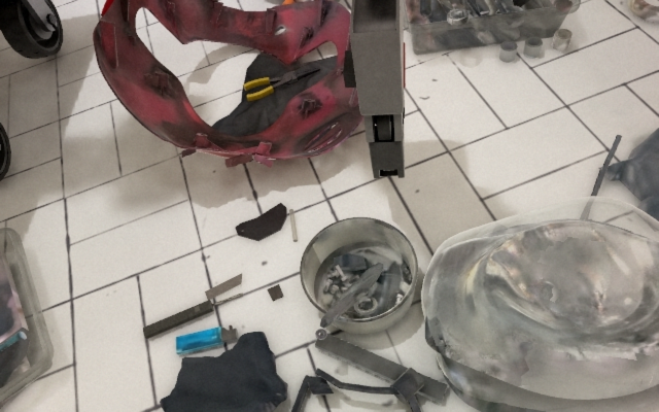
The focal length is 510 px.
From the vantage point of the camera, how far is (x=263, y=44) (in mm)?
973

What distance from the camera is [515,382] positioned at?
1.719 ft

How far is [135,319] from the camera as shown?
2.307 feet

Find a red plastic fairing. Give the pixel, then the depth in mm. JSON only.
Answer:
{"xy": [173, 108], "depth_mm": 785}

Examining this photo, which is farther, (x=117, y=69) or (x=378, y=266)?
(x=117, y=69)

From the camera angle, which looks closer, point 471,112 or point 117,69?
point 117,69

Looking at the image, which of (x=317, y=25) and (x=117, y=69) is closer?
(x=117, y=69)

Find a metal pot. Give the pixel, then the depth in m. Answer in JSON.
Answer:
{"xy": [356, 241], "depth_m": 0.708}

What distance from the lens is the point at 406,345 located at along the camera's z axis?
2.052 ft

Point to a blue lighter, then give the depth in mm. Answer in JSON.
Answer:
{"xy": [204, 337], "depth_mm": 660}

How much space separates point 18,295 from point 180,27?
50.4 cm

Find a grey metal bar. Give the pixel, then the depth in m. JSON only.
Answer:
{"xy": [380, 367], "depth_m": 0.602}

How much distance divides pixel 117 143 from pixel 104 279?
0.271 meters

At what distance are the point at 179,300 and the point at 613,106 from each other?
70.3 cm

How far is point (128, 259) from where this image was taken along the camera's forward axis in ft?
2.499

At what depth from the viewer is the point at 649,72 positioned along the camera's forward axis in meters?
0.805

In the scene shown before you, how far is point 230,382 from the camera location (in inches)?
23.57

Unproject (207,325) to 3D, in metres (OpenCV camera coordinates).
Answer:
(-0.163, 0.160, 0.681)

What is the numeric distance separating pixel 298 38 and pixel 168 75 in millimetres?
257

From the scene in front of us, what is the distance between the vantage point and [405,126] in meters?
0.822

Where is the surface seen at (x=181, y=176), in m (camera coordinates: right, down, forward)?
(-0.242, -0.048, 0.837)
